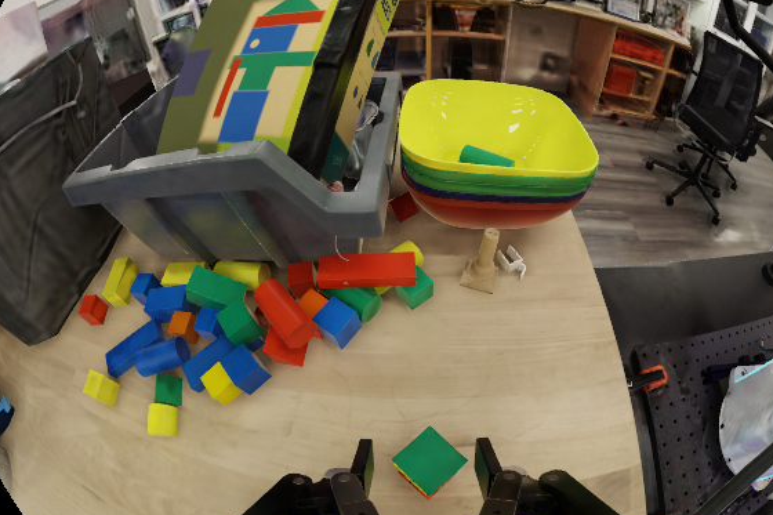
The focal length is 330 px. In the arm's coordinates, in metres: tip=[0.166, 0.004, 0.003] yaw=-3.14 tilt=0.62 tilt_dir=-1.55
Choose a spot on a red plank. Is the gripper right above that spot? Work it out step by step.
Red plank: at (337, 269)
Spot straight below the gripper: (423, 453)
Error right in the image ≈ -0.075 m
Error up in the image ≈ 0.154 m
Image right, in the arm's axes = (cos(yaw), sin(yaw)) = (cos(-3.14), sin(-3.14)) = (-1.000, -0.002)
Image up, in the arm's axes = (-sin(yaw), cos(yaw)) = (0.002, -1.000)
Move = error right × image right + error up × image up = -0.075 × (-1.000, -0.002) + 0.154 × (0.002, -1.000) = (0.075, -0.154) m
New position = tip + move = (0.166, 0.004) + (0.075, -0.154) = (0.241, -0.150) m
Length of the move = √(0.075² + (-0.154)²) = 0.171 m
Lined up (within 0.02 m)? 0.171 ≥ 0.02, so no
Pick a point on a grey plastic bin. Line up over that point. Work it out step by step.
Grey plastic bin: at (265, 213)
Spot straight below the gripper: (423, 453)
Error right in the image ≈ -0.134 m
Error up in the image ≈ 0.176 m
Image right, in the arm's axes = (cos(yaw), sin(yaw)) = (cos(-3.14), sin(-3.14)) = (-1.000, -0.002)
Image up, in the arm's axes = (-sin(yaw), cos(yaw)) = (0.002, -1.000)
Move = error right × image right + error up × image up = -0.134 × (-1.000, -0.002) + 0.176 × (0.002, -1.000) = (0.134, -0.176) m
New position = tip + move = (0.166, 0.004) + (0.134, -0.176) = (0.300, -0.172) m
Length of the move = √(0.134² + (-0.176)²) = 0.221 m
Lined up to begin with (within 0.02 m)? 0.221 ≥ 0.02, so no
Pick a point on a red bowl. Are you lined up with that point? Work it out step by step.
Red bowl: at (470, 216)
Spot straight below the gripper: (423, 453)
Error right in the image ≈ 0.046 m
Error up in the image ≈ 0.204 m
Image right, in the arm's axes = (cos(yaw), sin(yaw)) = (cos(-3.14), sin(-3.14)) = (-1.000, -0.002)
Image up, in the arm's axes = (-sin(yaw), cos(yaw)) = (0.002, -1.000)
Move = error right × image right + error up × image up = 0.046 × (-1.000, -0.002) + 0.204 × (0.002, -1.000) = (-0.046, -0.204) m
New position = tip + move = (0.166, 0.004) + (-0.046, -0.204) = (0.120, -0.200) m
Length of the move = √((-0.046)² + (-0.204)²) = 0.209 m
Lined up (within 0.02 m)? 0.209 ≥ 0.02, so no
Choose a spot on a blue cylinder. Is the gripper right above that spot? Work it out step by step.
Blue cylinder: at (173, 347)
Spot straight below the gripper: (423, 453)
Error right in the image ≈ -0.238 m
Error up in the image ≈ 0.069 m
Image right, in the arm's axes = (cos(yaw), sin(yaw)) = (cos(-3.14), sin(-3.14)) = (-1.000, -0.002)
Image up, in the arm's axes = (-sin(yaw), cos(yaw)) = (0.002, -1.000)
Move = error right × image right + error up × image up = -0.238 × (-1.000, -0.002) + 0.069 × (0.002, -1.000) = (0.238, -0.069) m
New position = tip + move = (0.166, 0.004) + (0.238, -0.069) = (0.404, -0.065) m
Length of the move = √(0.238² + (-0.069)²) = 0.248 m
Lined up (within 0.02 m)? 0.248 ≥ 0.02, so no
